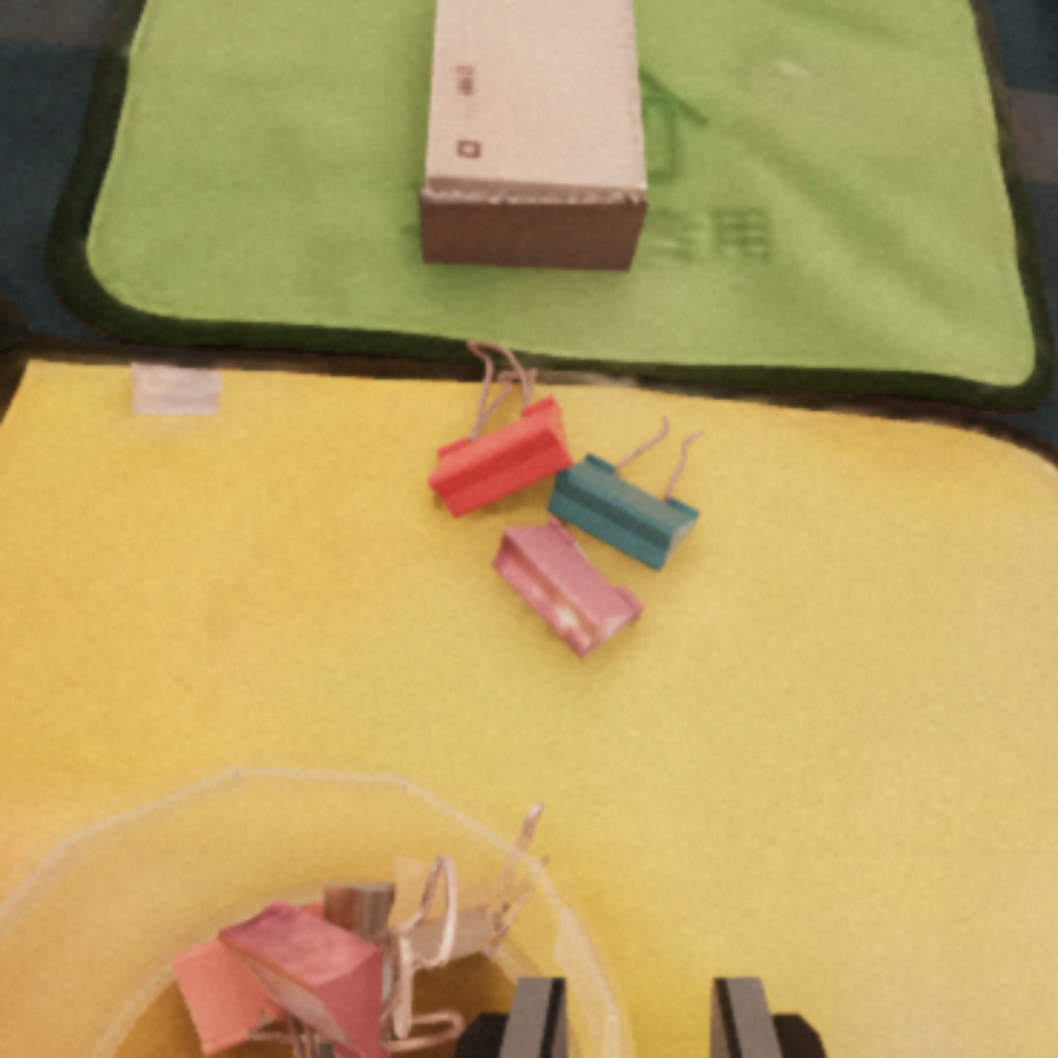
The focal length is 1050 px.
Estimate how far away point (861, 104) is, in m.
0.353
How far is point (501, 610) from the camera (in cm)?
24.4
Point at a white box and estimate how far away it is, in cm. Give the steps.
Location: (524, 47)
Opposite edges: (431, 83), (640, 92)
Apparent size = sqrt((640 - 431)^2 + (92 - 83)^2) = 209 px
Actual size ≈ 5.8 cm
Depth = focal length * actual size / apparent size = 1050 * 5.8 / 209 = 29.1 cm
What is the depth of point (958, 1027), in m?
0.212
